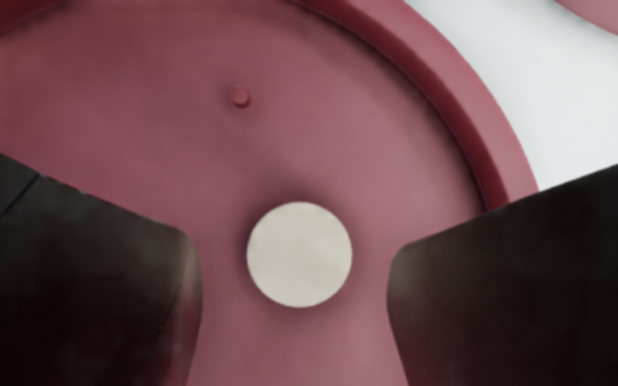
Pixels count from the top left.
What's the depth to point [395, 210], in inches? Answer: Its depth is about 4.0in.
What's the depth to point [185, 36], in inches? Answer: Its depth is about 4.0in.
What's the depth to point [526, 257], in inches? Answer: Its depth is about 1.4in.
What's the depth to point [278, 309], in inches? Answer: Its depth is about 4.0in.
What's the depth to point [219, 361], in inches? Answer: Its depth is about 4.0in.
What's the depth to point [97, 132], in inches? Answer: Its depth is about 4.0in.
